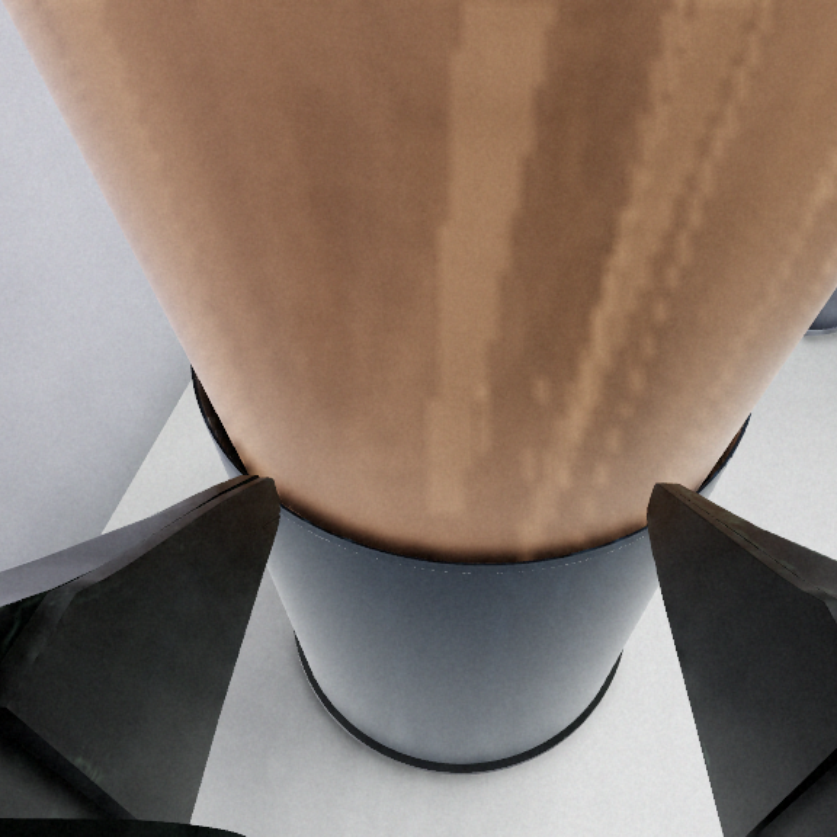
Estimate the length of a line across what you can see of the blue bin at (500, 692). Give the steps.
Physical span ≈ 16.3 cm
Edges: (295, 634), (621, 654)
Span in pixels = √((621 - 295)² + (654 - 634)²) = 327 px
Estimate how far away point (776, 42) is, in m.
0.08
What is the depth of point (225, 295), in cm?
13.0
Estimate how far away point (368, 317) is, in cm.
11.8
